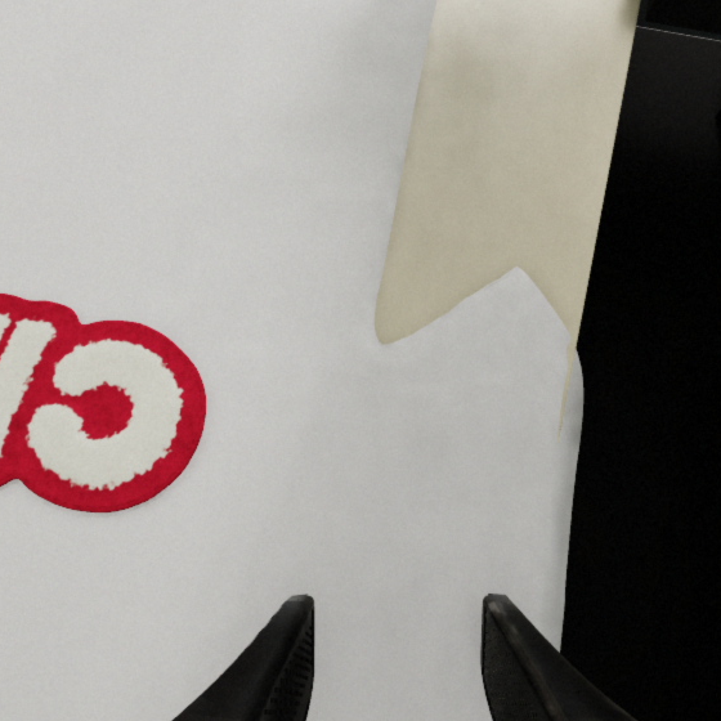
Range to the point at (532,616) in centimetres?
It's about 14.7 centimetres away.
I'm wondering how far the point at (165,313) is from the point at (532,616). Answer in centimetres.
Approximately 20.0 centimetres.
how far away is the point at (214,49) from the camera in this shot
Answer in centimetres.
Close to 25.0 centimetres.
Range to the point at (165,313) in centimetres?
20.1 centimetres.
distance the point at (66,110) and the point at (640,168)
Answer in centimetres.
That's roughly 39.4 centimetres.
